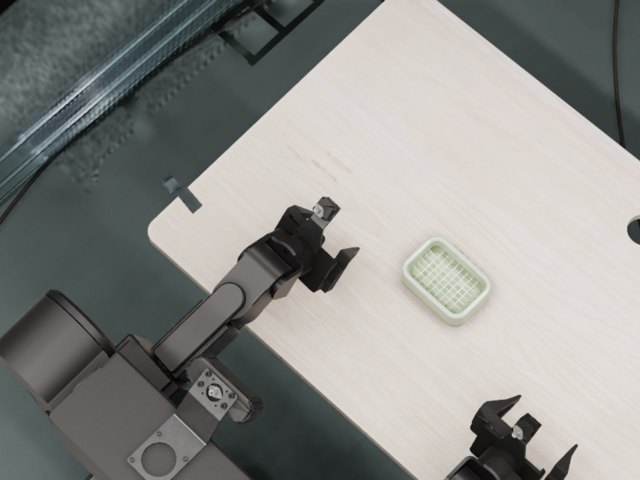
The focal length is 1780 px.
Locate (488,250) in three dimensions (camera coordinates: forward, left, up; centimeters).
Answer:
(264.6, -24.9, -1.6)

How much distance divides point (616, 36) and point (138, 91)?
3.067 feet

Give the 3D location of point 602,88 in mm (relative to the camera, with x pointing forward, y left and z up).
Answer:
(3443, -545, 293)

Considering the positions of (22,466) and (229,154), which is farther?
(22,466)

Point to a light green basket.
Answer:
(440,241)

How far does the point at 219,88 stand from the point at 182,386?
1130 mm

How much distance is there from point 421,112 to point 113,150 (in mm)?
867

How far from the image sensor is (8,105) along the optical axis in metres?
3.445

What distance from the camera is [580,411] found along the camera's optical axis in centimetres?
254.8

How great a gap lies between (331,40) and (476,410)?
1.152 m

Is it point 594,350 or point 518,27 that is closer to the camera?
point 594,350

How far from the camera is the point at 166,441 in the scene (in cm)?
201.1

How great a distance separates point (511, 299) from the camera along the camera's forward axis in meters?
2.615

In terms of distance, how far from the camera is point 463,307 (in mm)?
2609

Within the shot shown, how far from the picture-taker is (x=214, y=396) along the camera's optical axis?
1.995 metres

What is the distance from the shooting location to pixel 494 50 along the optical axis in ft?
9.106

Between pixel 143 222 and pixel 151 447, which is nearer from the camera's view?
pixel 151 447

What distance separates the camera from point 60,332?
206.6 cm
